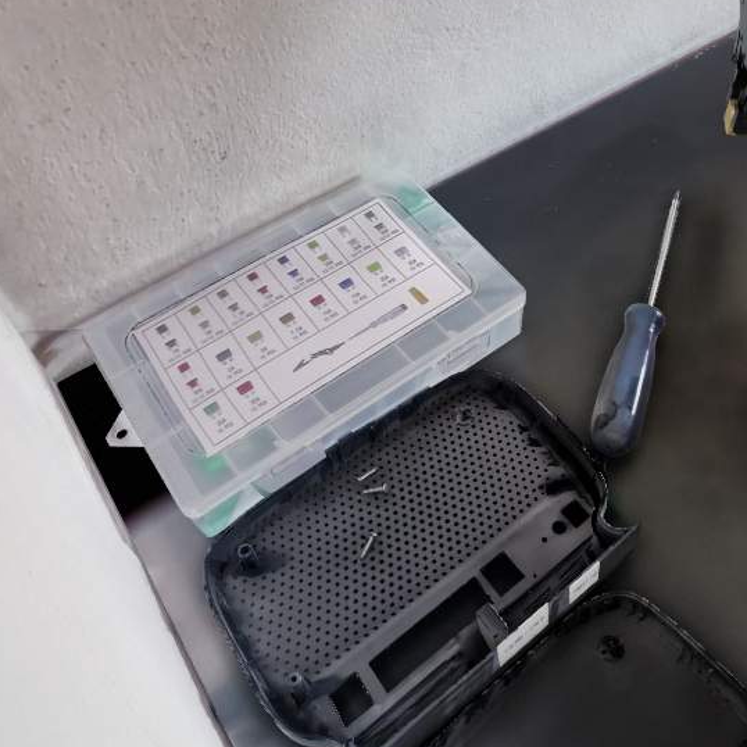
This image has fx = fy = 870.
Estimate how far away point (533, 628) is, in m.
0.367
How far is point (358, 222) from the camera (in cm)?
49.0
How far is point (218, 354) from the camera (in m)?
0.433
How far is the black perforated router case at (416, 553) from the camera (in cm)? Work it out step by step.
Physical span ≈ 17.9 cm
Endpoints: (256, 694), (567, 422)
Span in pixels = √((567 - 256)² + (694 - 422)²) = 413 px
Depth = focal length × physical span / span in pixels = 870 × 17.9 / 413 = 37.7 cm
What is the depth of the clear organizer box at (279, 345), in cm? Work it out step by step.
Physical span ≈ 20.2 cm
Endpoints: (128, 446), (461, 226)
Span in pixels = √((461 - 128)² + (446 - 226)²) = 399 px
Depth = focal length × physical span / span in pixels = 870 × 20.2 / 399 = 44.0 cm
